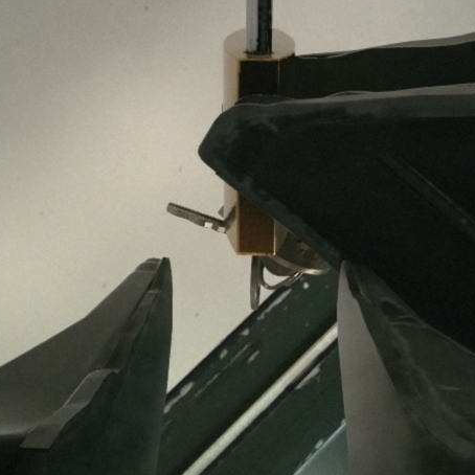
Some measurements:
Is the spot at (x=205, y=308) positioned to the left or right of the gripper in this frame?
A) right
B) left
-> B
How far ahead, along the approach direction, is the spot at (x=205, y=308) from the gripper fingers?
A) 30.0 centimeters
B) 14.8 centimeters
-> B
